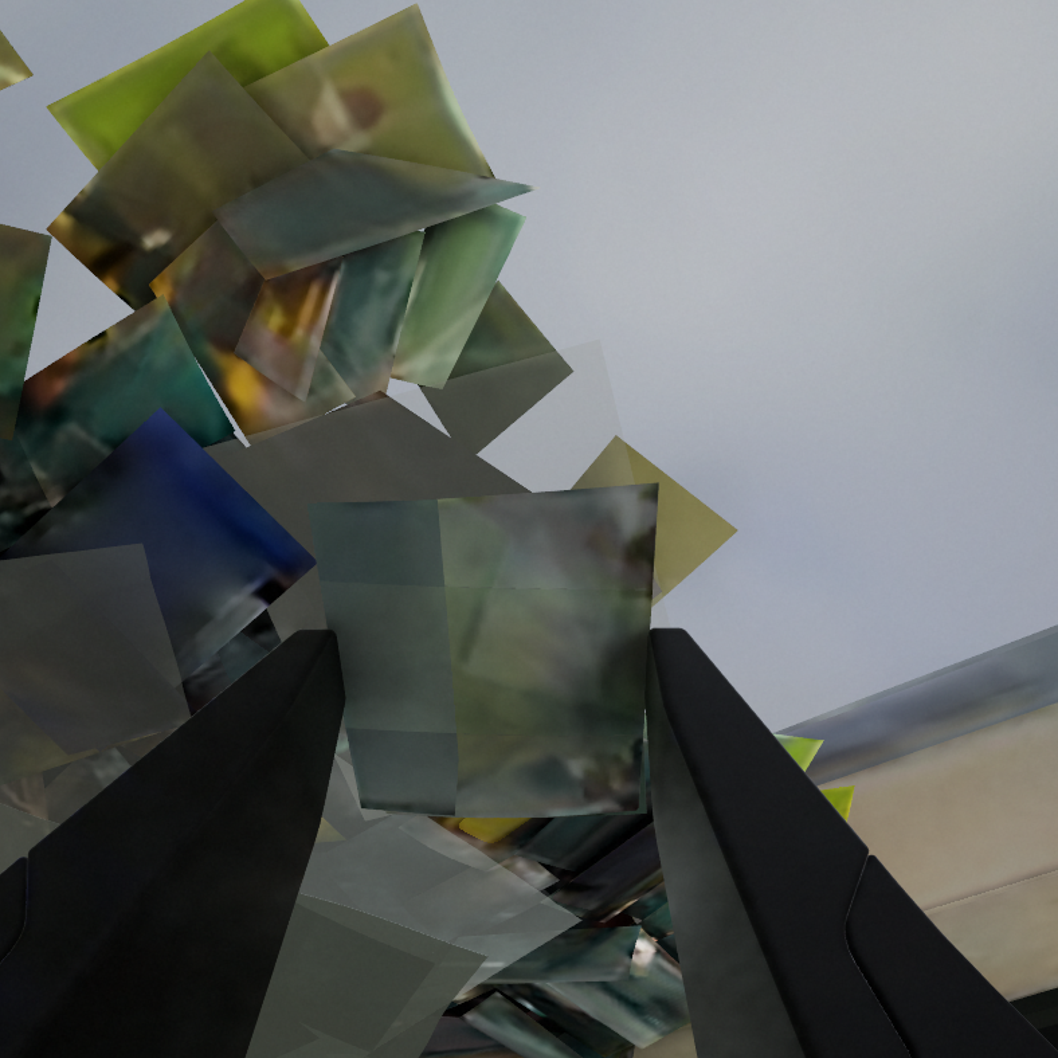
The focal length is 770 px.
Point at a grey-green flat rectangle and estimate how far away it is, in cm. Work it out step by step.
Location: (497, 724)
Endpoints: (341, 666), (646, 648)
Span in the image = √((646 - 341)² + (666 - 648)²) = 306 px
Actual span ≈ 3.5 cm
Distance from the camera = focal length × actual span / span in the image = 770 × 3.5 / 306 = 8.8 cm
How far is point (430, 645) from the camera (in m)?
0.09
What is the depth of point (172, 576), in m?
0.14
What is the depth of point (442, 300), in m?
0.13
